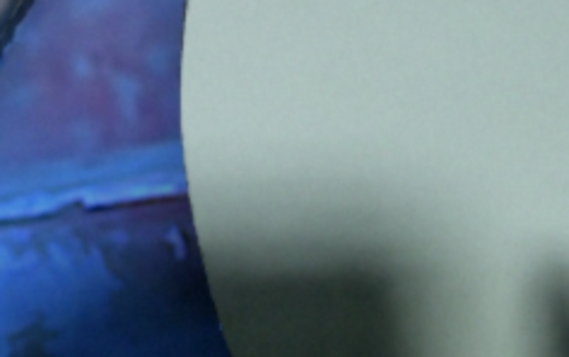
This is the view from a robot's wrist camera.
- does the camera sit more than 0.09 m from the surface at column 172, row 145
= Yes.
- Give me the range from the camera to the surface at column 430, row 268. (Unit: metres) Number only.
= 0.204
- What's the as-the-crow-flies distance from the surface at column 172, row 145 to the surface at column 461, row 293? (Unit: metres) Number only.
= 0.053
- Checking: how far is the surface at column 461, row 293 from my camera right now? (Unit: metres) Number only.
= 0.206
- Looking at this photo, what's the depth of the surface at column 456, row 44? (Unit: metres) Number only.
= 0.197
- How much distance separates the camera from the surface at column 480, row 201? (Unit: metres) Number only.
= 0.203
